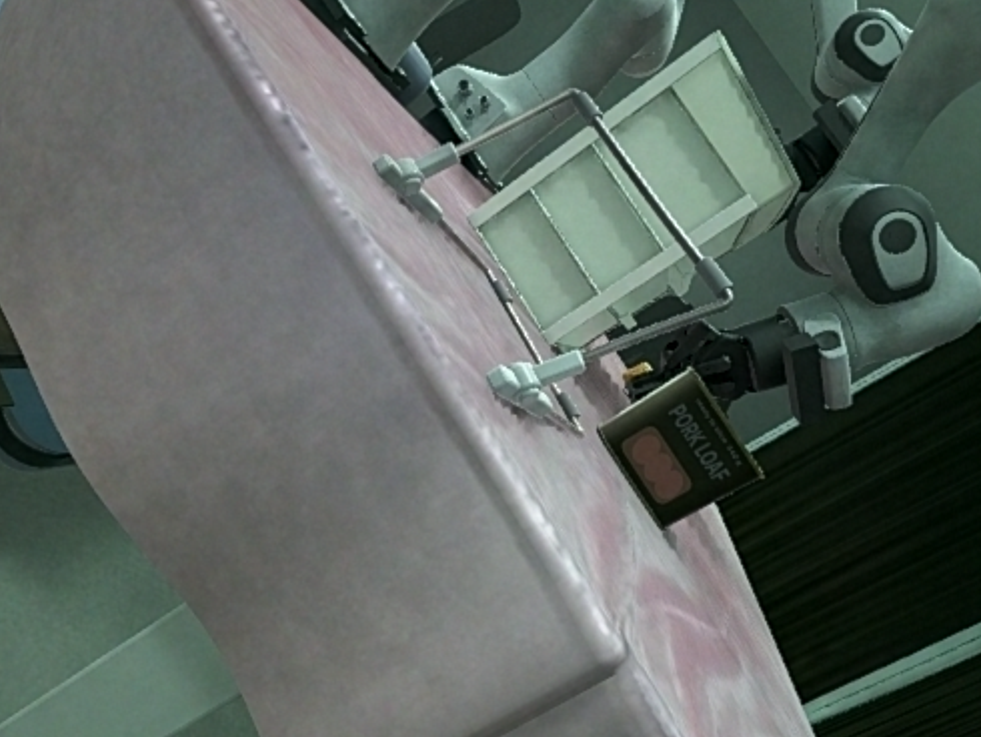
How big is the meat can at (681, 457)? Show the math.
True span ≈ 9.3 cm
Edges: (644, 398), (712, 504)
Span in pixels = √((712 - 644)² + (504 - 398)²) = 126 px
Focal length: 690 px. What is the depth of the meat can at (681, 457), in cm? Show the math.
Distance = focal length × true span / span in pixels = 690 × 9.3 / 126 = 50.9 cm
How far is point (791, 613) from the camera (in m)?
1.66
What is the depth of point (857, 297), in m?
0.68
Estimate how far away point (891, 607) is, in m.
1.59
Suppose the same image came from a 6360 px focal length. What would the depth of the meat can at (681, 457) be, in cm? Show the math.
Distance = focal length × true span / span in pixels = 6360 × 9.3 / 126 = 469.4 cm
